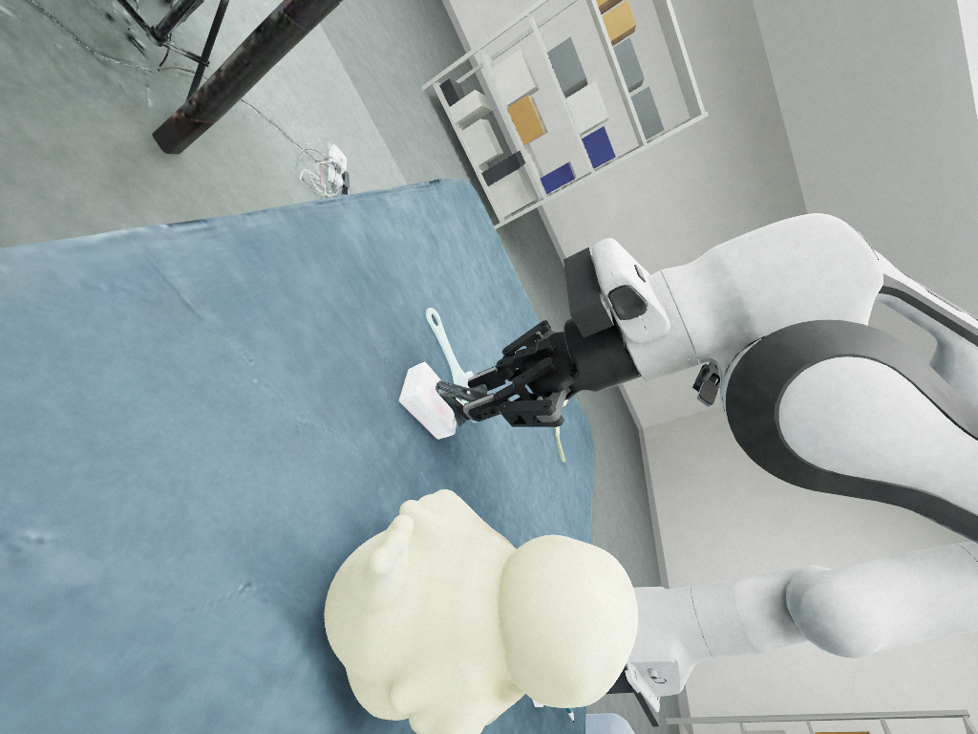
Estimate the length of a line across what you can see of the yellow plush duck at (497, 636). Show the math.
Actual size ≈ 17.2 cm
Edges: (335, 574), (614, 681)
Apparent size = √((614 − 335)² + (681 − 574)²) = 299 px
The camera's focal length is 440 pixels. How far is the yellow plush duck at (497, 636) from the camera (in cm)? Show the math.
Distance = focal length × actual size ÷ apparent size = 440 × 17.2 ÷ 299 = 25.3 cm
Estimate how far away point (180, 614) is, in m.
0.227
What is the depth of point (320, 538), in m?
0.317
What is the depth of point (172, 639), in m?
0.221
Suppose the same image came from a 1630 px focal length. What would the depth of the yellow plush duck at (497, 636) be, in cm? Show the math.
Distance = focal length × actual size ÷ apparent size = 1630 × 17.2 ÷ 299 = 93.8 cm
